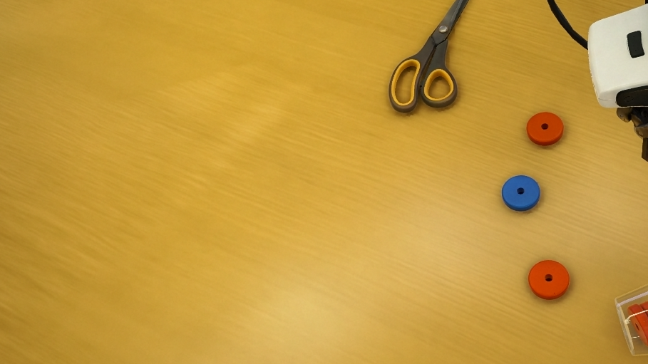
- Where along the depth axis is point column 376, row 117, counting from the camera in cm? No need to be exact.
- 97 cm or so.
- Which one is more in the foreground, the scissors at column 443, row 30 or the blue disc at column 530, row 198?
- Pretty sure it's the blue disc.
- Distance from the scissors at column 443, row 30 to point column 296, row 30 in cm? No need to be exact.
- Best guess: 18 cm.
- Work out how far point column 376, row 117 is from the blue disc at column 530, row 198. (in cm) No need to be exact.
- It comes to 20 cm.
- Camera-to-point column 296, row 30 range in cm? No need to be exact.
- Looks like 107 cm.
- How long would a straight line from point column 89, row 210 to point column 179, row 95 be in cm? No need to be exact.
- Roughly 17 cm.
